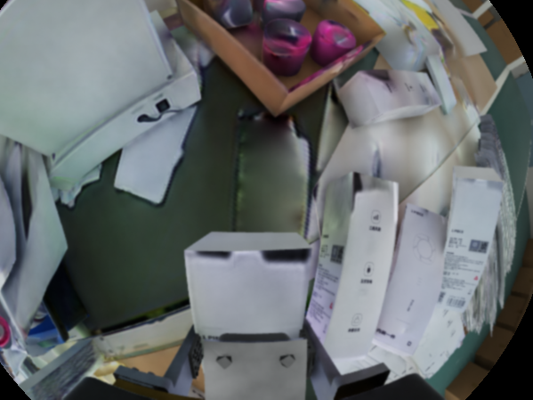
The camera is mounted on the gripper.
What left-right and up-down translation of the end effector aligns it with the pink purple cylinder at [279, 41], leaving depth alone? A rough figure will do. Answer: Just 4 cm to the right and 28 cm up.
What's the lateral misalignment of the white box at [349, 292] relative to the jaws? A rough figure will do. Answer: 9 cm to the right, roughly.
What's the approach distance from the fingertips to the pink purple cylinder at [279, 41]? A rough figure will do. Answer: 8 cm.
